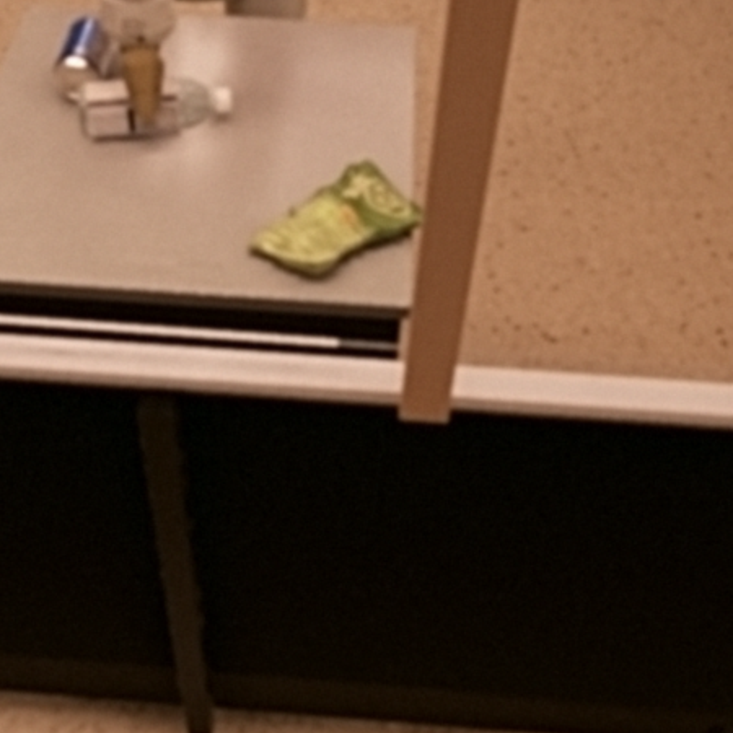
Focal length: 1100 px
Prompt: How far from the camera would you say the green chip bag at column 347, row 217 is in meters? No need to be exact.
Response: About 1.3 metres from the camera.

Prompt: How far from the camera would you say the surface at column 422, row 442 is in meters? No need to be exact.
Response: About 1.2 metres from the camera.

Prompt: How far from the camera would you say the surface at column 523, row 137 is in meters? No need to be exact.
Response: About 2.9 metres from the camera.

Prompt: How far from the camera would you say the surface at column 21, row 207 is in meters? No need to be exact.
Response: About 1.3 metres from the camera.

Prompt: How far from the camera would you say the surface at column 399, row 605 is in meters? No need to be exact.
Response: About 1.5 metres from the camera.

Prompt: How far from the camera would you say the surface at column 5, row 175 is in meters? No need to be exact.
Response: About 1.4 metres from the camera.

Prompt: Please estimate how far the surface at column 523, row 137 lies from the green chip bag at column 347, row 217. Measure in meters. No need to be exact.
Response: Approximately 1.8 metres.

